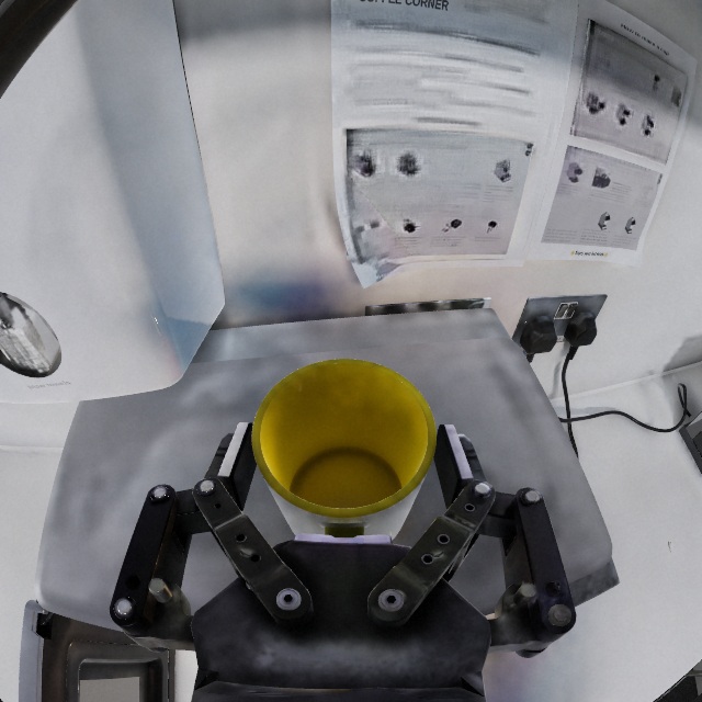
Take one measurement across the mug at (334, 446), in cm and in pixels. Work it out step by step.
Real size ≈ 7.7 cm
Edge pixels: (252, 442), (434, 453)
Size in the image = √((434 - 252)² + (453 - 442)²) = 182 px
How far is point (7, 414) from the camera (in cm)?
40.2
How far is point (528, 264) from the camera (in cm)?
35.1
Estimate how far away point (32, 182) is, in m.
0.106
